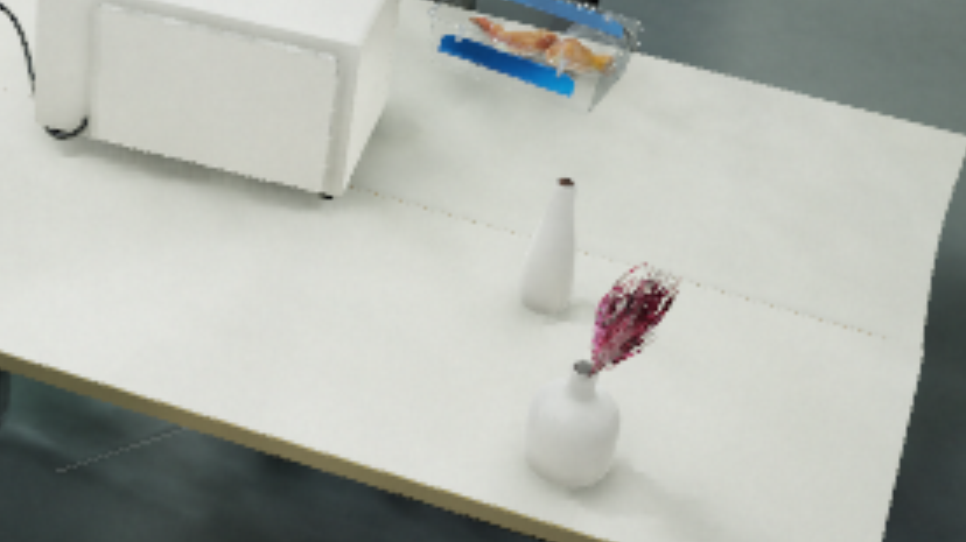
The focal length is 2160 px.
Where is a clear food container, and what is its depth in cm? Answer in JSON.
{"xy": [460, 47], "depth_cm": 223.8}
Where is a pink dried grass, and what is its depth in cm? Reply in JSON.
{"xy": [635, 326], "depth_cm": 167.2}
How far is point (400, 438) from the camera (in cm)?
178.7
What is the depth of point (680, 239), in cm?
205.4
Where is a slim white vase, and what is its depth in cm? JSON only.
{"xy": [533, 281], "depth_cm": 192.1}
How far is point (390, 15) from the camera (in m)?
2.07
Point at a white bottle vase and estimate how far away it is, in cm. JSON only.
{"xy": [579, 414], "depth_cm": 172.2}
